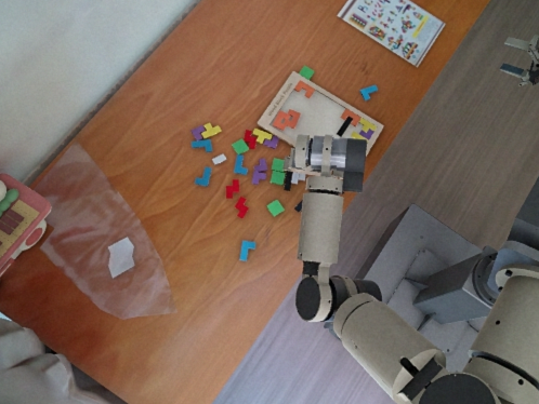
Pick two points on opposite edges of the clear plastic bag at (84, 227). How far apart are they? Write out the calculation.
True span ~ 39.0 cm
Edges: (44, 177), (155, 315)
Span in the image = sqrt((155 - 44)**2 + (315 - 177)**2) = 177 px
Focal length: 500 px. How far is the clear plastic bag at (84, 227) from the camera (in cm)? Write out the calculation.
Depth = focal length * true span / span in the image = 500 * 39.0 / 177 = 110.2 cm
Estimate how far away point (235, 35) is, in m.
1.255
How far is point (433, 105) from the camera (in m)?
2.156
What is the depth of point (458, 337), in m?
1.619
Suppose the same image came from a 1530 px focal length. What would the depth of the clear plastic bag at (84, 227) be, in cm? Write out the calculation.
Depth = focal length * true span / span in the image = 1530 * 39.0 / 177 = 337.1 cm
